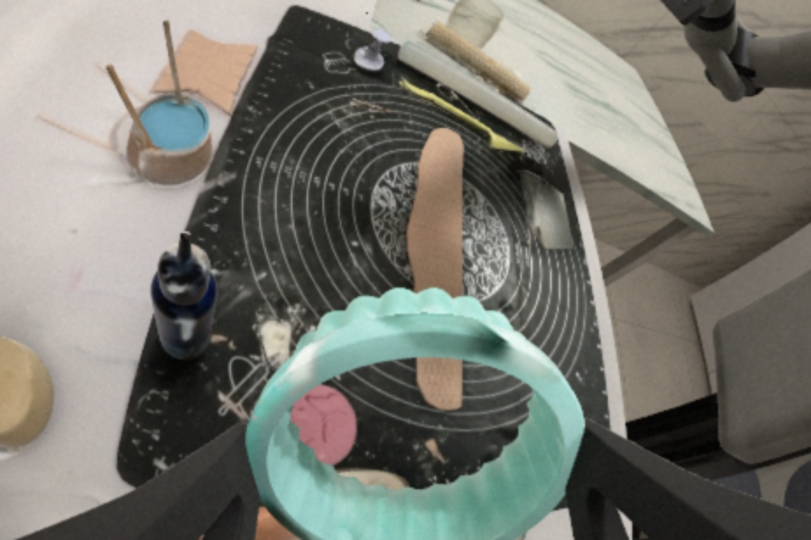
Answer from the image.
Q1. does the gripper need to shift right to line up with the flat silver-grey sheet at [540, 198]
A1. Yes

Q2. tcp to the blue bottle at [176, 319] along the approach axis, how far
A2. About 3.5 in

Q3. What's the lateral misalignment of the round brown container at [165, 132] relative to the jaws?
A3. 6.6 in left

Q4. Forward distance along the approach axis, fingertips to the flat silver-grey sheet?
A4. About 15.6 in

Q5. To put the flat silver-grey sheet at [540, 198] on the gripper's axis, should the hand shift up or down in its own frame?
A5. Down

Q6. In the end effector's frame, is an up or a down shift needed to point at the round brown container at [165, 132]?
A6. Up

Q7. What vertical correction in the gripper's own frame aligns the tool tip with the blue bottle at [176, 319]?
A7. 0.9 in down

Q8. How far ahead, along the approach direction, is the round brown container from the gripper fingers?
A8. About 8.9 in

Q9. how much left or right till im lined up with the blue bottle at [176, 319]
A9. 3.9 in left

